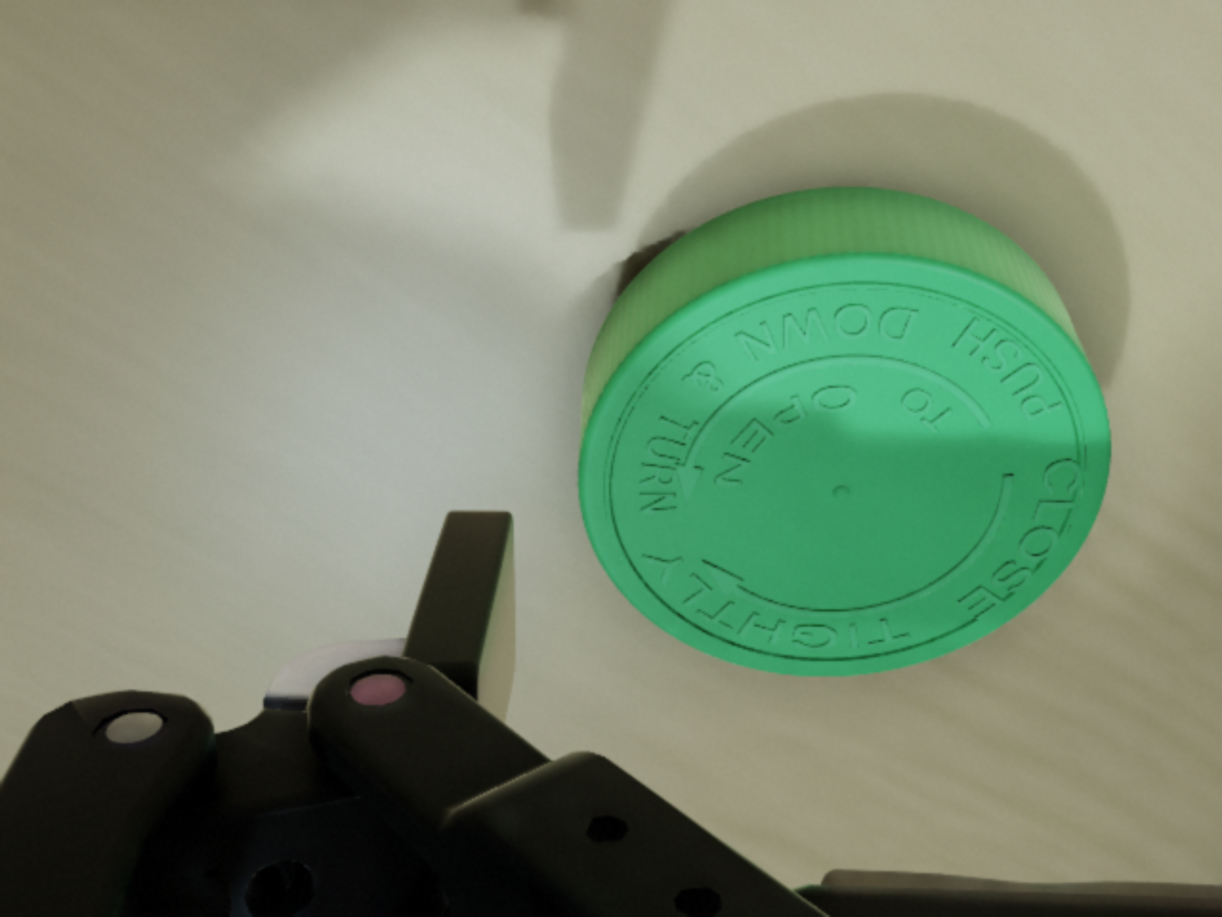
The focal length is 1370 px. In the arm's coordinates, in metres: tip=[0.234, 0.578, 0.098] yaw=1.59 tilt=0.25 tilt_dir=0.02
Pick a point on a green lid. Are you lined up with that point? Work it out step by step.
Green lid: pixel (928, 363)
Spot straight below the gripper: (853, 488)
Offset right in the picture ≈ 0.006 m
Offset up in the picture ≈ 0.020 m
Picture right, in the arm's axes = (cos(yaw), sin(yaw)) = (cos(1.59), sin(1.59)) = (-0.019, 1.000)
Picture up, in the arm's axes = (-sin(yaw), cos(yaw)) = (-1.000, -0.019)
Move = offset right × picture right + offset up × picture up = 0.006 × (-0.019, 1.000) + 0.020 × (-1.000, -0.019) = (-0.020, 0.006) m
New position = tip + move = (0.234, 0.578) + (-0.020, 0.006) = (0.214, 0.584) m
Distance to move = √((-0.020)² + 0.006²) = 0.021 m
Lined up (within 0.02 m)? 0.021 ≥ 0.02, so no
